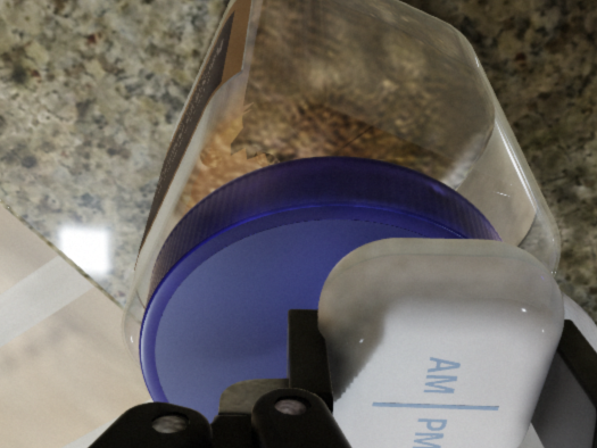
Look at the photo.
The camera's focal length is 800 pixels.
**Question:** Depth estimate for the spot at pixel <107, 265>, please. (Unit: millimeters)
**Answer:** 431 mm or so.

**Question:** Using depth, how far is the pill box at pixel <395, 340> from the spot at pixel <315, 438>? (Unit: millimeters)
**Answer:** The distance is about 35 mm.

**Question:** what is distance of the pill box at pixel <395, 340> to the camera
(Unit: millimeters)
**Answer:** Approximately 145 mm.

**Question:** Given the spot at pixel <59, 113> and the spot at pixel <315, 438>, return the one closer to the camera.
**Answer:** The spot at pixel <315, 438> is closer to the camera.

**Question:** Relative to the camera, is the spot at pixel <50, 13> nearer than the spot at pixel <439, 237>? True or false?
**Answer:** False

**Question:** Please tell me the depth of the spot at pixel <225, 361> as seen from the camera. (Unit: millimeters)
**Answer:** Maybe 234 mm.

**Question:** What's the camera depth reading for the spot at pixel <192, 36>? (Unit: millimeters)
**Answer:** Roughly 358 mm.

